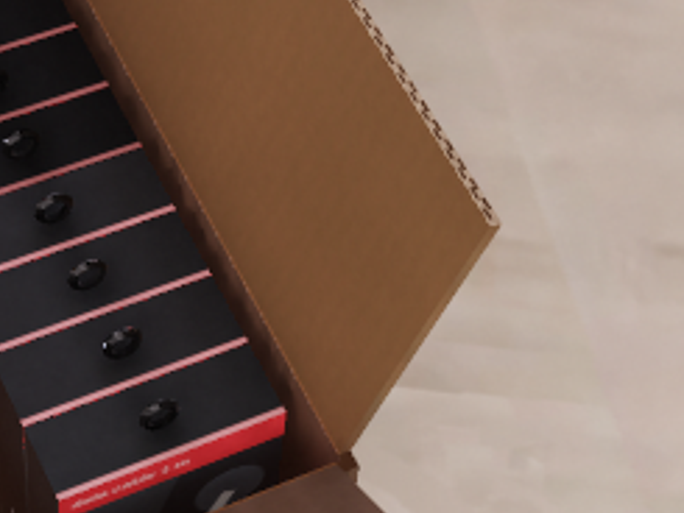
Q1. Say the depth of point (37,6). Answer in centimeters. No need to be exact.
A1. 84cm

Q2. Say the depth of point (199,338). Answer in centimeters. No need to be exact.
A2. 77cm

Q3. Say the depth of point (1,138). Answer in centimeters. No need to be exact.
A3. 81cm

